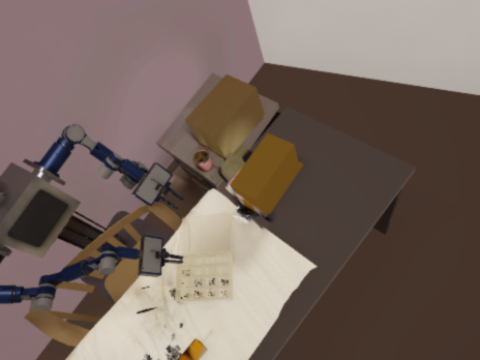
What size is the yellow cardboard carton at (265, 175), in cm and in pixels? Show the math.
True size ≈ 32.9 cm
Endpoints: (245, 205), (289, 141)
Apparent size = √((289 - 245)² + (205 - 141)²) = 78 px
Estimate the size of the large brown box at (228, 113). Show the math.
True size ≈ 39.6 cm
Endpoints: (201, 144), (254, 86)
Apparent size = √((254 - 201)² + (144 - 86)²) = 79 px
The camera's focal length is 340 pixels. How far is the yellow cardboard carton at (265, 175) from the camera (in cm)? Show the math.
Depth = focal length × true size / apparent size = 340 × 32.9 / 78 = 143.4 cm
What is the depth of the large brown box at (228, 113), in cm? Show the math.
Depth = focal length × true size / apparent size = 340 × 39.6 / 79 = 170.4 cm
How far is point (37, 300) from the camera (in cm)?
124.3
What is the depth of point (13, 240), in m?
1.304
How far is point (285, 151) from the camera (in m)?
1.358
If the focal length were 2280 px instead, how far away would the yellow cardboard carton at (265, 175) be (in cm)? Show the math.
Depth = focal length × true size / apparent size = 2280 × 32.9 / 78 = 961.7 cm
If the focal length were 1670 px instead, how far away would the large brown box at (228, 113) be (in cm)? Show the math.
Depth = focal length × true size / apparent size = 1670 × 39.6 / 79 = 837.1 cm
